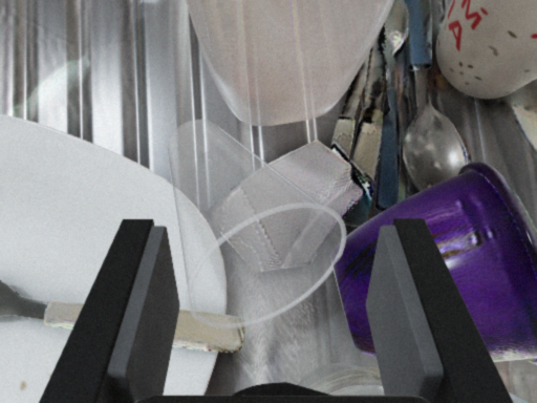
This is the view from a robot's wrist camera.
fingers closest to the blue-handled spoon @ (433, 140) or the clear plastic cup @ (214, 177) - the clear plastic cup
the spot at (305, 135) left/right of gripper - right
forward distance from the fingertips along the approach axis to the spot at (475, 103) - 183mm
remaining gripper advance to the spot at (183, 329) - 69mm
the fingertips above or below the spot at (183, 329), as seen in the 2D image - above
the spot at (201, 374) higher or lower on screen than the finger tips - lower
